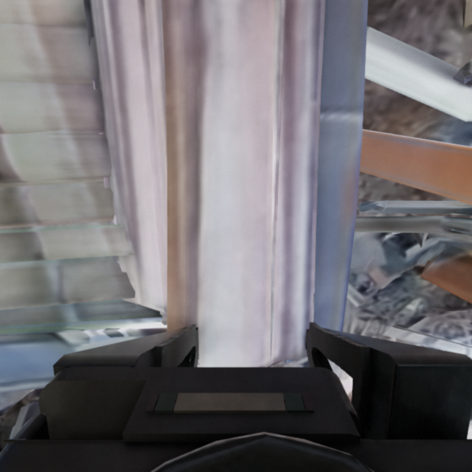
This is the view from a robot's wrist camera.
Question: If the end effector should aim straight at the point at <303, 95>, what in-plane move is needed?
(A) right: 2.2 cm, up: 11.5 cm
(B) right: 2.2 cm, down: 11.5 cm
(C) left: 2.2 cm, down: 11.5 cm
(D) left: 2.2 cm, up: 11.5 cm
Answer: (A) right: 2.2 cm, up: 11.5 cm

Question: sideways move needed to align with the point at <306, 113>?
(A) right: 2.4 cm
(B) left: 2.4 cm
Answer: (A) right: 2.4 cm

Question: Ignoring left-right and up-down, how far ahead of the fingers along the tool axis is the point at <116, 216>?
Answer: 0.7 cm

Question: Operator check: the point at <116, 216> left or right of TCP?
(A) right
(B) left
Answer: (B) left

